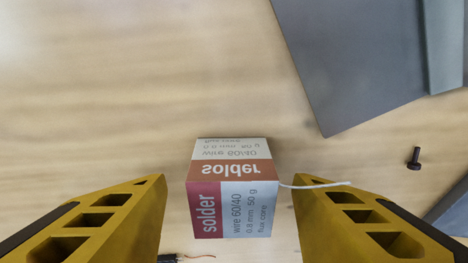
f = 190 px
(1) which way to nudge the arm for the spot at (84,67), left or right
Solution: left
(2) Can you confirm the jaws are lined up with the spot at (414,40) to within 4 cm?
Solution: No
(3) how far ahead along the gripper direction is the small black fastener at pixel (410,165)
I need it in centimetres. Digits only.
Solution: 0.9
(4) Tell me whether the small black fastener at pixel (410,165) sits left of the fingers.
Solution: No
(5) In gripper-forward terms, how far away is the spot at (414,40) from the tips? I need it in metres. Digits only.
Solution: 0.014
